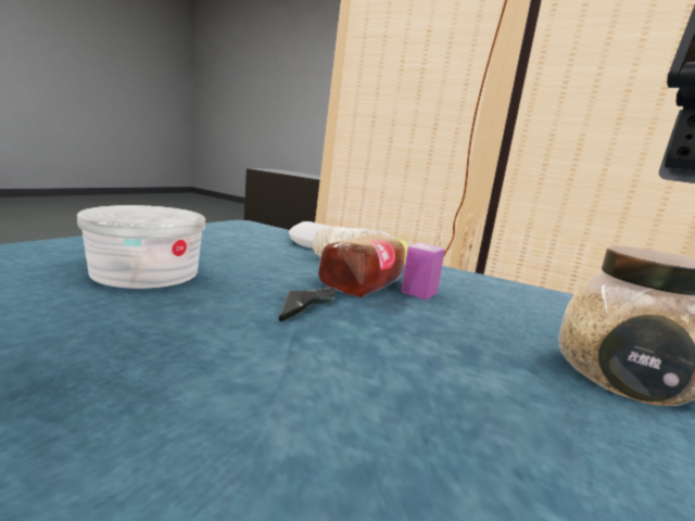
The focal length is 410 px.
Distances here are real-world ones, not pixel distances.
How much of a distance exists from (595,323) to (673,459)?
8.8 cm

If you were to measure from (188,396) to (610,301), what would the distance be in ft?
0.908

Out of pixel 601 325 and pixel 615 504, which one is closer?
pixel 615 504

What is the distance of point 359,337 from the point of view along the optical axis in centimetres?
32.8

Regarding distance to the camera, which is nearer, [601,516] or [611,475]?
[601,516]

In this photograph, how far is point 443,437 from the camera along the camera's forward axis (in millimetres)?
218

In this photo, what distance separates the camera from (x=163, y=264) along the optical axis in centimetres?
37.8

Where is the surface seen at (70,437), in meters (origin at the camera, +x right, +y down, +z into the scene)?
(-0.128, 0.082, 0.189)

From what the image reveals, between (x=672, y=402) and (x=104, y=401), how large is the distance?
34.9 cm

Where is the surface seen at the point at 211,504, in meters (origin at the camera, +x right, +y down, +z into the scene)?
(-0.054, 0.097, 0.163)

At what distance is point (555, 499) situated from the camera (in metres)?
0.185

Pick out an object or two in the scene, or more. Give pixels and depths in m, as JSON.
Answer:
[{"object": "purple box", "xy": [429, 268], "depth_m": 0.424}, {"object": "white tub", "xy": [158, 258], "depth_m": 0.373}, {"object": "reddish brown bottle", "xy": [348, 259], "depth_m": 0.419}]

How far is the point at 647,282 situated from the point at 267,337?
0.263 meters

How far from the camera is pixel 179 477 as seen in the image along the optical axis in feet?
0.572

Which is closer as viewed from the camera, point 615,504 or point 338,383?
point 615,504

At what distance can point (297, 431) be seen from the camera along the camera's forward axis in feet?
0.691

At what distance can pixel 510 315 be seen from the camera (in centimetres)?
41.6

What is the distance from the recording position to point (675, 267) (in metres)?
0.259
